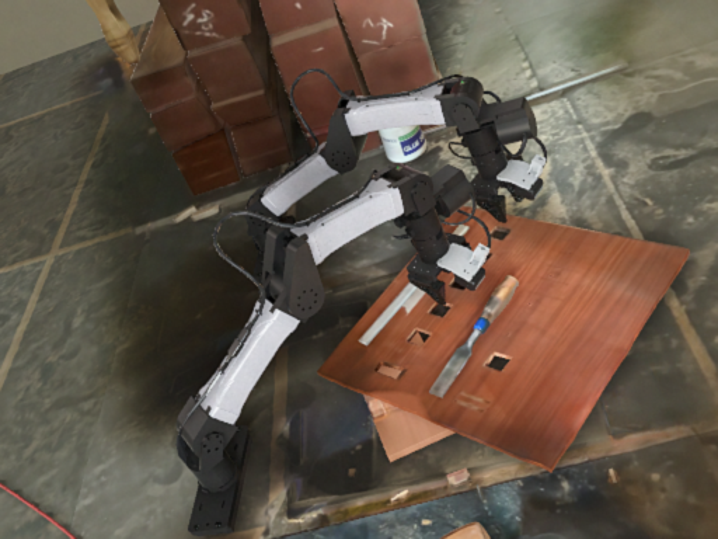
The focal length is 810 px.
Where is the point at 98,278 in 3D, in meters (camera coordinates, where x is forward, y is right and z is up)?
(1.959, -0.632, -0.022)

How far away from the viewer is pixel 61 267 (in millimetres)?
2059

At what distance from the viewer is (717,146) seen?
158.2 centimetres

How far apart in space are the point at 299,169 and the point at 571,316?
60.0 cm

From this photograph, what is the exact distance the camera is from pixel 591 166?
5.461 feet

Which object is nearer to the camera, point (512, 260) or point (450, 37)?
point (512, 260)

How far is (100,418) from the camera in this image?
1.568 m

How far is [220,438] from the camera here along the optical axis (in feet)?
4.075

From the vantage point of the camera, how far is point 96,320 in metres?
1.827

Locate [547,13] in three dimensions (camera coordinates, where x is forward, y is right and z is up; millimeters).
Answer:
(2243, 525, 712)

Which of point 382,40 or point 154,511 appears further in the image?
point 382,40

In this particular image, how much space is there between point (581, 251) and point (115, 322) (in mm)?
1016

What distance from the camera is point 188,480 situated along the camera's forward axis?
137.4 cm

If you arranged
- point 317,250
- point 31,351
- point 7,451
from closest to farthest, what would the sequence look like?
1. point 317,250
2. point 7,451
3. point 31,351

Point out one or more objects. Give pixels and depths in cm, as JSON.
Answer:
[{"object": "wooden offcut", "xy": [390, 418], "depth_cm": 131.2}, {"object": "long narrow strip", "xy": [379, 322], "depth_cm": 147.0}, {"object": "brown wooden board", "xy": [561, 375], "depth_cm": 125.4}]

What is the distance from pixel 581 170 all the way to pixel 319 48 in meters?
0.642

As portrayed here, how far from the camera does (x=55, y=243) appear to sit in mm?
2164

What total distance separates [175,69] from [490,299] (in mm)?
962
